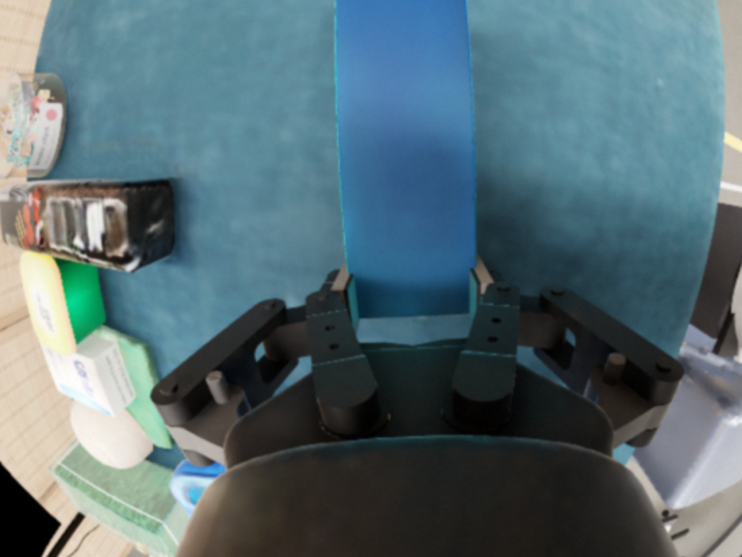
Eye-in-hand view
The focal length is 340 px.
left-right and up-down from the gripper axis to the white carton located at (98, 359) (cm): left: 27.9 and down: 9.2
the black container located at (94, 210) alignment move from the tool axis (cm): left: 21.0 and up: 3.8
the clear tub located at (49, 147) side relative to gripper (left/right): left
depth to the clear tub located at (49, 147) (cm): 17.7
the white carton located at (98, 359) forward offset from the jaw tips along the tool axis (cm): 2.0
